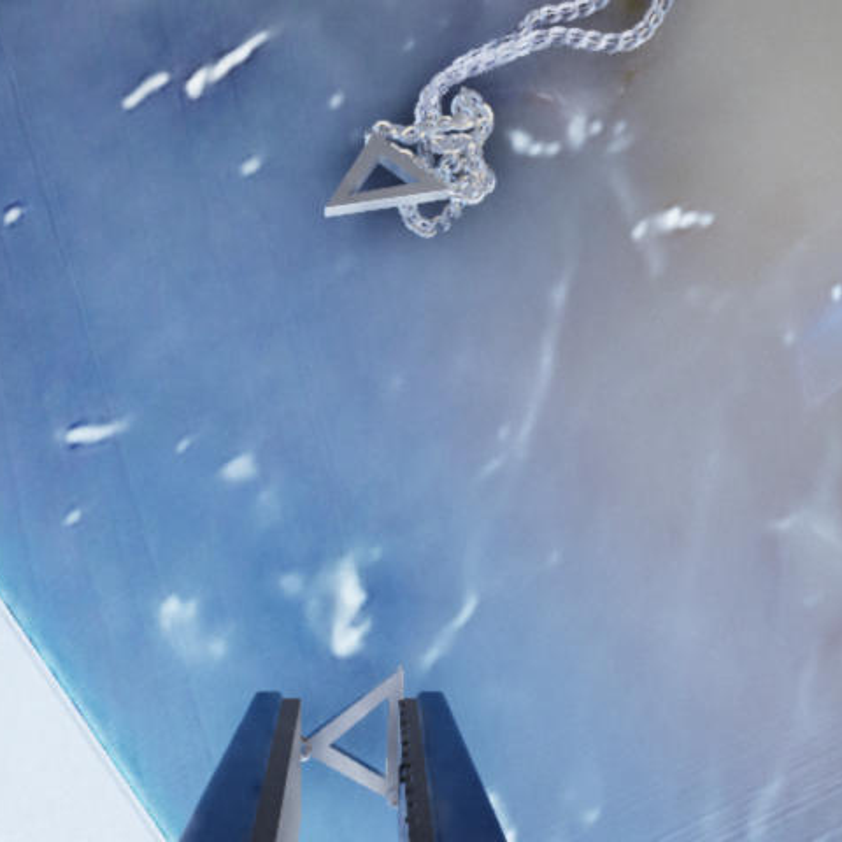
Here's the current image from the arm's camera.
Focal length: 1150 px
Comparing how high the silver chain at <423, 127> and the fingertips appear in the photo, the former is higher.
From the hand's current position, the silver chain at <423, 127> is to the right.
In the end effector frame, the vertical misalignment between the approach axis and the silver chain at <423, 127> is 103mm up.
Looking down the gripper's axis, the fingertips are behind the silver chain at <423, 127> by 16mm.
